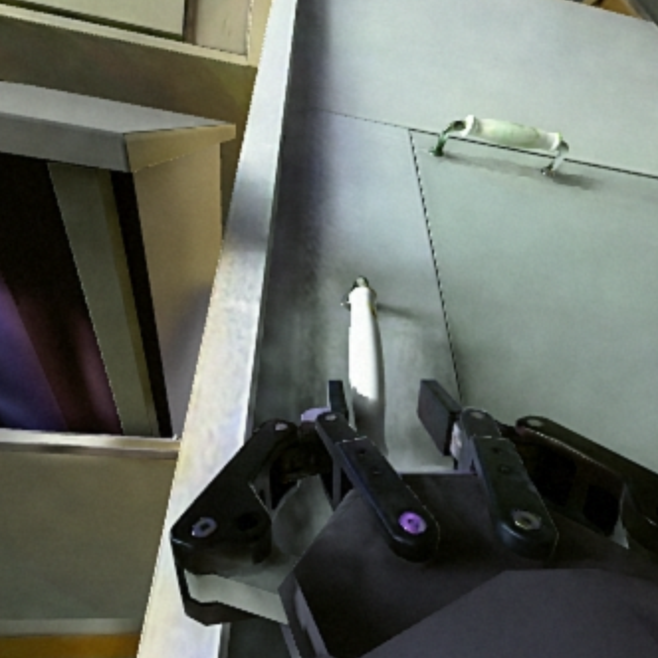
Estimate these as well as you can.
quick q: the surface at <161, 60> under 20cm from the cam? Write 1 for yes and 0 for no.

0

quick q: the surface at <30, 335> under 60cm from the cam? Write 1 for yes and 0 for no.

1

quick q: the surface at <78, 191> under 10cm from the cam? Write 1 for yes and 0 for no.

0

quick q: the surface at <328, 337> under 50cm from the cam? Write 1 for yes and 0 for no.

1

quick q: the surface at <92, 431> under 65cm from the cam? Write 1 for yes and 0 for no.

1

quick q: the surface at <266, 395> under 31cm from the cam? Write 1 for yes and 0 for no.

1

